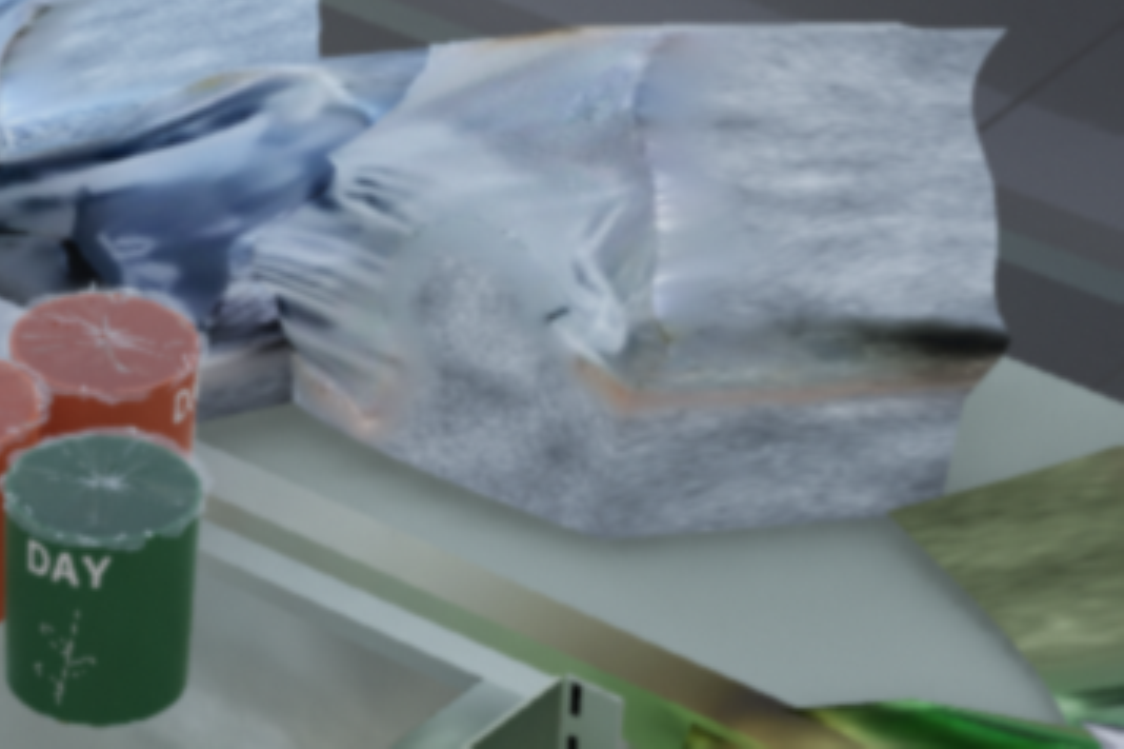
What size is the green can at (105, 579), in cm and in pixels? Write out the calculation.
True size ≈ 11.8 cm
Edges: (105, 426), (105, 726)
Apparent size = 726 − 426 = 300 px
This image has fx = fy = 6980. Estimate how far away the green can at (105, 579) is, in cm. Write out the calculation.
Depth = focal length × true size ÷ apparent size = 6980 × 11.8 ÷ 300 = 274.5 cm
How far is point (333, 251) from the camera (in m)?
2.90
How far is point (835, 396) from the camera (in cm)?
284.8
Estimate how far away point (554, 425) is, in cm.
285.9
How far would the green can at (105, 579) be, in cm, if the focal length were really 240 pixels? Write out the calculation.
Depth = focal length × true size ÷ apparent size = 240 × 11.8 ÷ 300 = 9.4 cm
